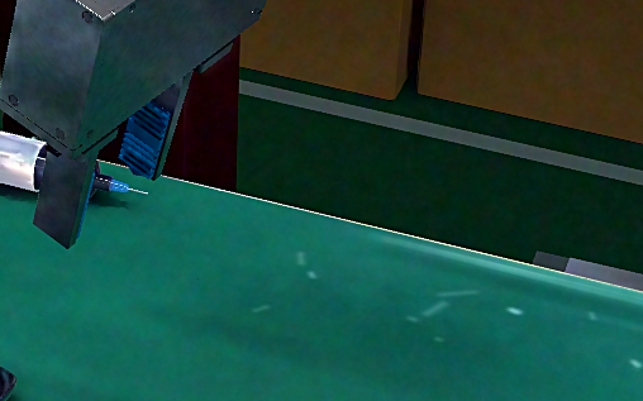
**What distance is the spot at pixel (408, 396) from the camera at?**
1021 millimeters

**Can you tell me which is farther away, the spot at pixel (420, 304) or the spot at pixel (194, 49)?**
the spot at pixel (420, 304)

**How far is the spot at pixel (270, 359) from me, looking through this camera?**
1038 millimeters

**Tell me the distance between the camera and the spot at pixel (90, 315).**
1059 millimeters

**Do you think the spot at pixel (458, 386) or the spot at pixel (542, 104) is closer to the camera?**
the spot at pixel (458, 386)

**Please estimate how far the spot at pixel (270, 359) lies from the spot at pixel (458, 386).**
98 millimeters

